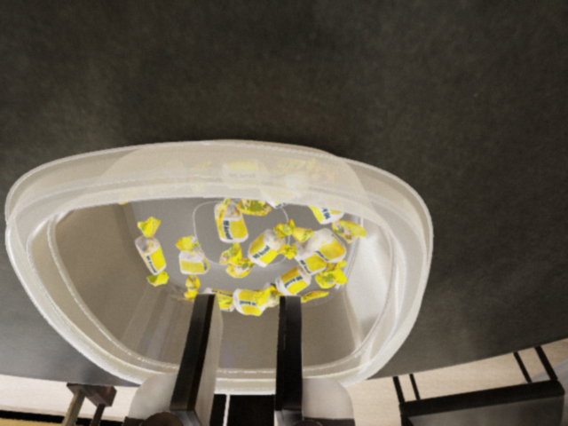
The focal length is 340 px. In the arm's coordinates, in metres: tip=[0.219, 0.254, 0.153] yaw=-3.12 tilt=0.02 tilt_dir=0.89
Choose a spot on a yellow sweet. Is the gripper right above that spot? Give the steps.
Yellow sweet: pixel (231, 215)
Where the gripper would land: (261, 194)
Error right in the image ~ -0.016 m
Error up in the image ~ -0.015 m
Image right, in the arm's axes = (cos(yaw), sin(yaw)) = (cos(-3.12), sin(-3.12)) = (-1.000, -0.022)
Image up, in the arm's axes = (-sin(yaw), cos(yaw)) = (0.022, -1.000)
Move = error right * image right + error up * image up = -0.016 * (-1.000, -0.022) + (-0.015) * (0.022, -1.000) = (0.016, 0.015) m
Target = tip + move = (0.219, 0.254) + (0.016, 0.015) = (0.235, 0.269) m
Distance to move = sqrt(0.016**2 + 0.015**2) = 0.022 m
Lined up (within 0.02 m)? 0.022 >= 0.02, so no
